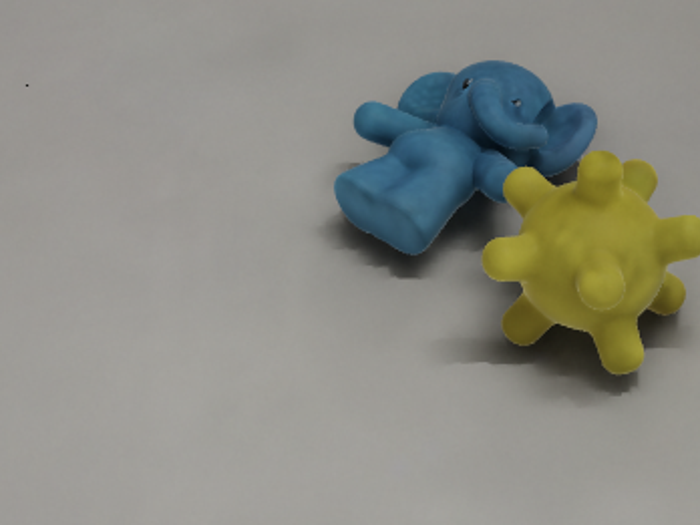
Question: Judge whether the surface at (79, 483) lies more than 27 cm away from the camera. Write 1 for yes and 0 for no.
Answer: 1

Question: how far past the blue toy at pixel (441, 167) is the surface at (477, 45), depth-wise
I need it in centimeters.
Answer: 9.6

Question: Checking: how far is the surface at (624, 353) from the yellow spiky toy at pixel (584, 260), in centimeters?
Answer: 3.5

Question: I want to know how far the surface at (316, 61) is from the camera. I need it in centimeters.
Answer: 70.1

Question: I need to know which of the surface at (521, 419) and the surface at (125, 218) is farther from the camera.
Answer: surface at (125, 218)

Question: Give me the depth of the yellow spiky toy at pixel (584, 260). I need it in centimeters.
Answer: 53.6

Question: What depth would a depth sensor at the camera report for the surface at (642, 216), in centimeters?
Answer: 54.5

Question: What's the depth to the surface at (624, 353), in centimeters?
Answer: 54.7

